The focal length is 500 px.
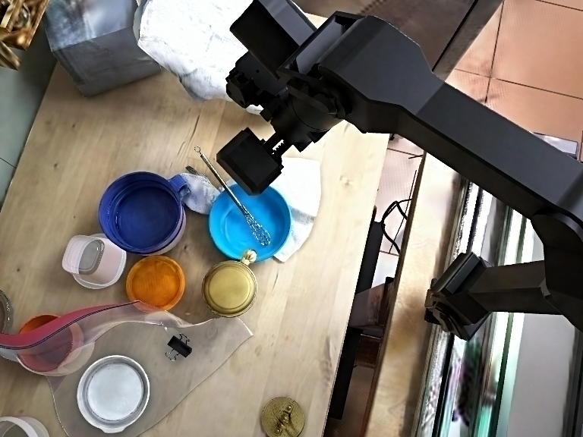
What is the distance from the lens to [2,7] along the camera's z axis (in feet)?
1.729

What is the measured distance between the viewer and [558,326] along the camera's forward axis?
2.536 ft

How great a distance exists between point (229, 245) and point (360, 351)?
2.994 feet

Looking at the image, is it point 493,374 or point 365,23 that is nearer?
point 365,23

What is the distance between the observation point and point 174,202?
2.342ft

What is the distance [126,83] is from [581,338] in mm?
800

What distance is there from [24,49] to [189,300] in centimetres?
37.6

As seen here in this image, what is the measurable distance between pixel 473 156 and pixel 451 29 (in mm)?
866

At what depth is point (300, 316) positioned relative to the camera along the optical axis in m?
0.719

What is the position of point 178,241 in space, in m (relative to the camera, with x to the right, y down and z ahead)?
(-0.165, 0.034, 0.736)

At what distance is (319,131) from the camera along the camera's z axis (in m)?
0.495

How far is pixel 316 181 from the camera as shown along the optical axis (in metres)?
0.755

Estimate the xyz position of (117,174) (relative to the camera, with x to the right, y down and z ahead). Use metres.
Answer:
(-0.261, -0.065, 0.754)

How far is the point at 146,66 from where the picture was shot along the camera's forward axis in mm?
762

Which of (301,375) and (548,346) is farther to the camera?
(548,346)

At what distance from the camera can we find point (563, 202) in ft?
1.045

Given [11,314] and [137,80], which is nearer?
[11,314]
